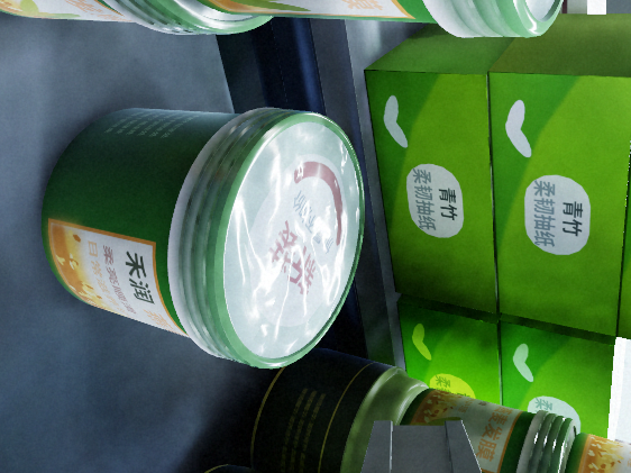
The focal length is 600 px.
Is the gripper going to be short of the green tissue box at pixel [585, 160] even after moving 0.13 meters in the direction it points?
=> yes
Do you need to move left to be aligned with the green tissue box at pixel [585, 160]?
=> no
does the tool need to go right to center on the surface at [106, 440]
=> no
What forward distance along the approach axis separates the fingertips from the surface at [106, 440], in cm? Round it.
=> Looking down the gripper's axis, the fingertips are behind the surface at [106, 440] by 11 centimeters.
